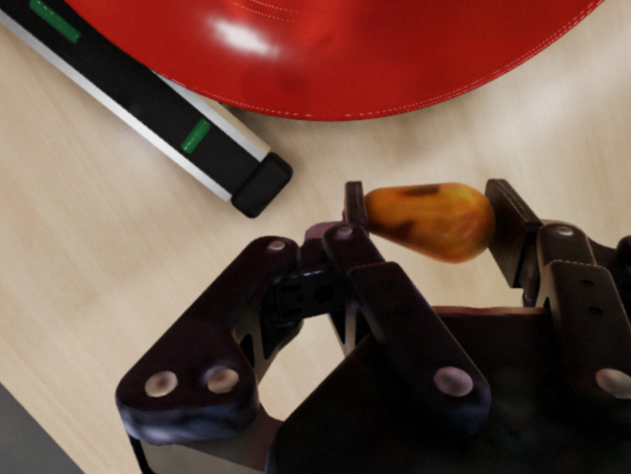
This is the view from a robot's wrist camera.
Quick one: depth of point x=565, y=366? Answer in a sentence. The camera sees point x=565, y=366 at a depth of 7.5 cm.
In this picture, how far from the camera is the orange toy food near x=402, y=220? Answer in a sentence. The orange toy food near x=402, y=220 sits 15.0 cm from the camera.
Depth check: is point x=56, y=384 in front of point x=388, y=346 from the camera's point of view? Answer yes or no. No
